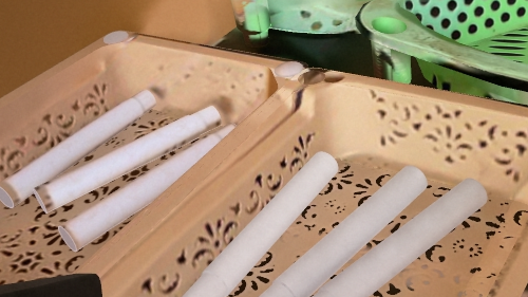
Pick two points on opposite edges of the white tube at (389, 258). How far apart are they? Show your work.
Real size: about 1.8 cm
Opposite edges: (378, 244), (400, 271)
Size in pixels = sqrt((400 - 378)^2 + (271 - 244)^2) = 35 px
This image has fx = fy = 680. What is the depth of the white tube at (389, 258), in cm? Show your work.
Depth = focal length * real size / size in pixels = 680 * 1.8 / 35 = 35.0 cm
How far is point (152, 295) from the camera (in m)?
0.348
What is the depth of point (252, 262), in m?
0.378
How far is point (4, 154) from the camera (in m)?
0.477
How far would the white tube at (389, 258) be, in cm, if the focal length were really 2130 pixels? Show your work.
Depth = focal length * real size / size in pixels = 2130 * 1.8 / 35 = 109.5 cm
